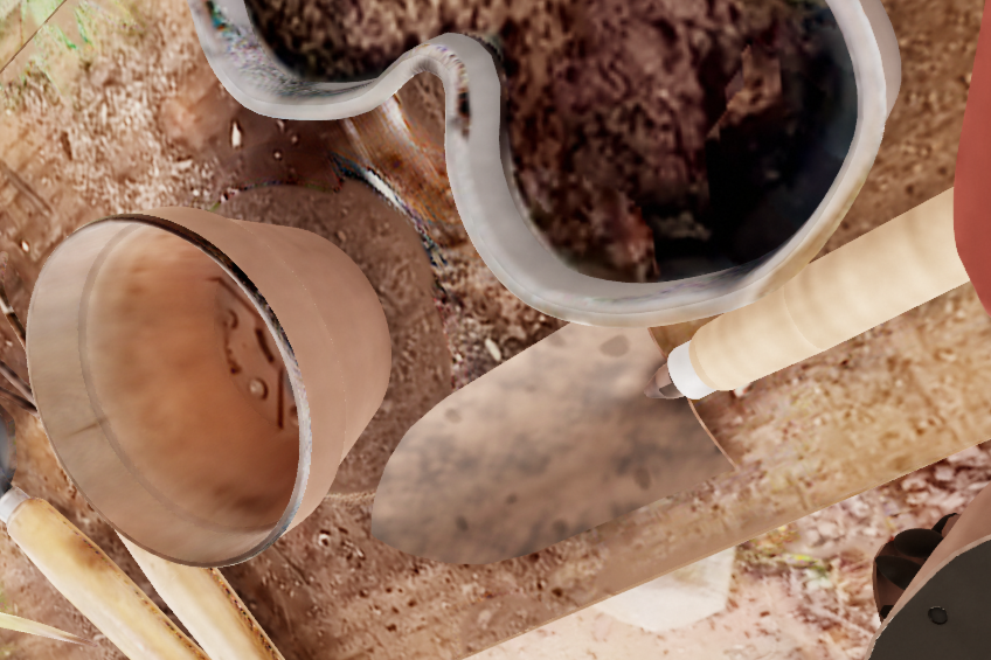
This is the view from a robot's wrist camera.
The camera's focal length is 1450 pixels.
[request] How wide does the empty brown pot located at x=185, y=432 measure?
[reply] Approximately 11 cm
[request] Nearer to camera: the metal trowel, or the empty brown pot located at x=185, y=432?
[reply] The metal trowel
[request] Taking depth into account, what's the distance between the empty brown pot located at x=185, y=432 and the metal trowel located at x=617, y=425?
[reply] Approximately 16 cm
